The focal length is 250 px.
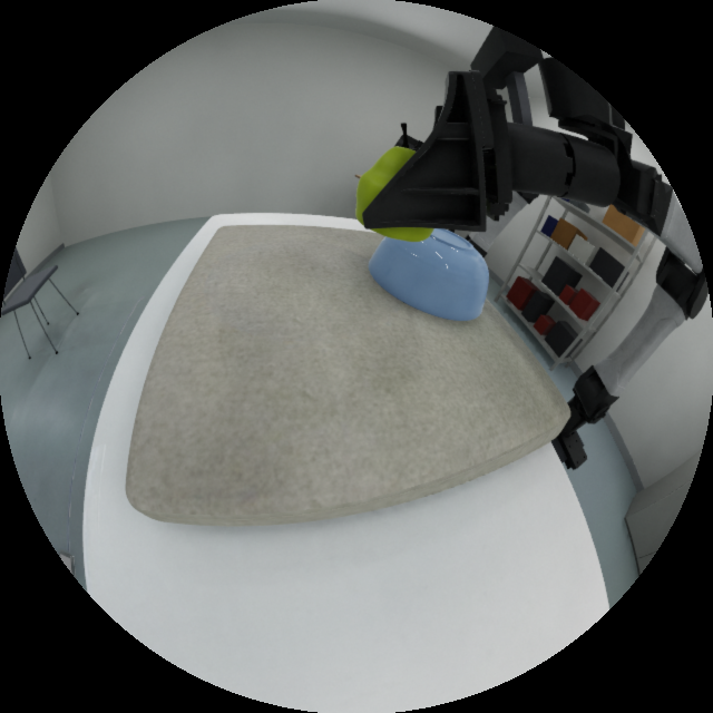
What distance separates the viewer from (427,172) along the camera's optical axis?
0.116 meters

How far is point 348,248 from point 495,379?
0.312m

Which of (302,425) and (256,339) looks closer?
(302,425)

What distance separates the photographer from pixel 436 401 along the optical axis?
211mm

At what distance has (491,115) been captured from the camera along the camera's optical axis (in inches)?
3.09

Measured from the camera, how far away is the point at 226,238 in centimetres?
35.5

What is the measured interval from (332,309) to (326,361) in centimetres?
7.8

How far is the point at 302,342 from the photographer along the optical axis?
0.226m

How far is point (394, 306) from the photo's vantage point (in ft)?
0.987

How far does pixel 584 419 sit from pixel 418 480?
0.419 m

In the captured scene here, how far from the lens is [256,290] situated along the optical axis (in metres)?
0.267

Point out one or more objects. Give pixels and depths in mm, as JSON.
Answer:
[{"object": "beige slab", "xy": [257, 416], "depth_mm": 166}, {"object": "blue bowl", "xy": [443, 281], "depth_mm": 283}]

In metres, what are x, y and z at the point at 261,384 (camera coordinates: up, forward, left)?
(-0.022, 0.185, 0.075)

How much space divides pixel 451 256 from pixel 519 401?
0.193 meters

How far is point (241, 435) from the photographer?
153 millimetres

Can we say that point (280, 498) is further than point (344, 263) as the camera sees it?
No

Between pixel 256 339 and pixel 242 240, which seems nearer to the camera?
pixel 256 339

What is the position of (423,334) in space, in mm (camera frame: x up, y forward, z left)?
(25, 275, -77)
